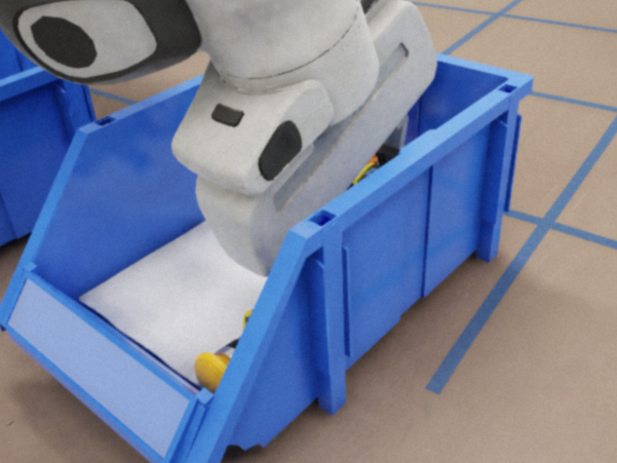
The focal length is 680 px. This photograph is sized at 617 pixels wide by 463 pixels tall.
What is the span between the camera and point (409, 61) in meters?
0.448

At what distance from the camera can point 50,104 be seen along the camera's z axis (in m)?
0.553

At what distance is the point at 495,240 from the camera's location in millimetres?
518

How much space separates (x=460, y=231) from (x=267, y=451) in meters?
0.207

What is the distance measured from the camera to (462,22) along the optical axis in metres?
0.975

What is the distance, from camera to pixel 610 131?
2.242 feet

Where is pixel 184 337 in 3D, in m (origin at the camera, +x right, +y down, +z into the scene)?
(-0.079, 0.067, 0.429)

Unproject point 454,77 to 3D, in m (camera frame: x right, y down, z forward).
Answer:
(0.106, -0.112, 0.493)

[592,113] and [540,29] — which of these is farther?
[540,29]

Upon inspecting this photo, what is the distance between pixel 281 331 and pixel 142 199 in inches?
7.10

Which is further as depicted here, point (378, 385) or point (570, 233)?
point (570, 233)

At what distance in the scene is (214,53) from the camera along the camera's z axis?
0.353 meters

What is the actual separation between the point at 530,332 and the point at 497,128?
14.0 cm

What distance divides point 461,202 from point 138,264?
23.6 centimetres

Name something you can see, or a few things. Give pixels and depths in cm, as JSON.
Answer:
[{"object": "blue bin", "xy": [410, 220], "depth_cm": 42.8}]

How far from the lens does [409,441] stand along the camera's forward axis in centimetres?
39.5

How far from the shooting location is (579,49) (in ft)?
2.838
